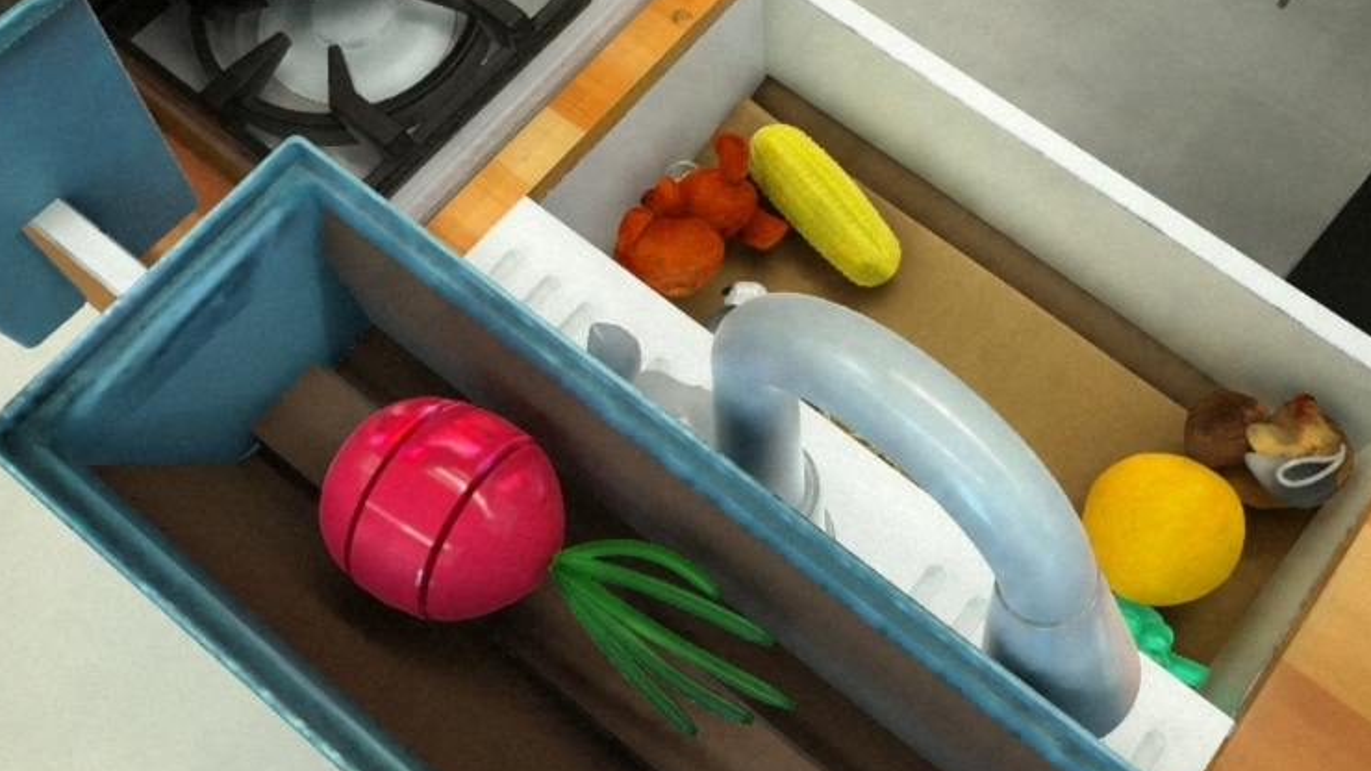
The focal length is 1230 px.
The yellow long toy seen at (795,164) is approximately 0.033 meters in width.
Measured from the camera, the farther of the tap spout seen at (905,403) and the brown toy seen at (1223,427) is the brown toy.
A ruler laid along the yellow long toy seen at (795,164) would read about 0.092 meters.
